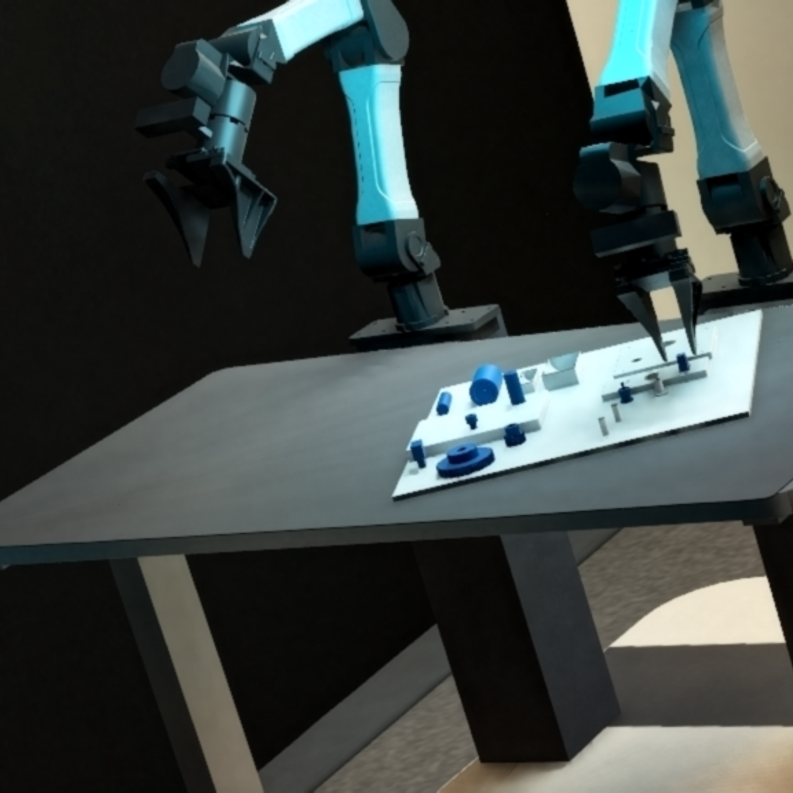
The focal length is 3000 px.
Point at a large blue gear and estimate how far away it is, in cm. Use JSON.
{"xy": [467, 453], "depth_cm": 314.4}
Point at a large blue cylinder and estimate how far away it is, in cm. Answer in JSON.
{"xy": [482, 379], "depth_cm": 335.9}
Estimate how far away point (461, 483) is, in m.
3.125
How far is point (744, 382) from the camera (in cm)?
315.1
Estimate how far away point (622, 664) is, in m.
4.115
